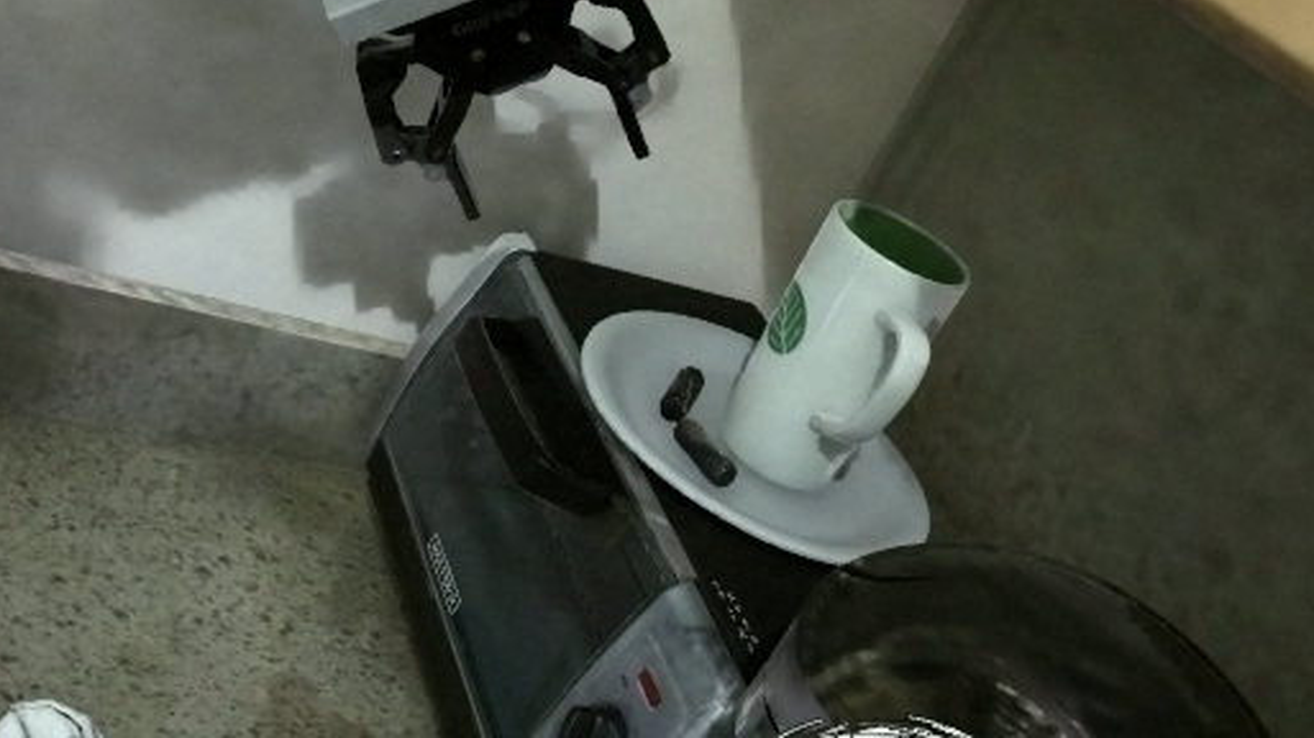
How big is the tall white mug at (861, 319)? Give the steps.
True span ≈ 16.5 cm
Edge pixels: (772, 481), (914, 225)
Span in the image = √((914 - 772)² + (481 - 225)²) = 293 px
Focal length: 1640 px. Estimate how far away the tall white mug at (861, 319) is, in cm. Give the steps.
Depth = focal length · true span / span in the image = 1640 · 16.5 / 293 = 92.4 cm
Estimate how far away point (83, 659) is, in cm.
87.8
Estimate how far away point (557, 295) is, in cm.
100.3
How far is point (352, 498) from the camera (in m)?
1.106
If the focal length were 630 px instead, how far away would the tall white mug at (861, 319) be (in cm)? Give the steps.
Depth = focal length · true span / span in the image = 630 · 16.5 / 293 = 35.5 cm
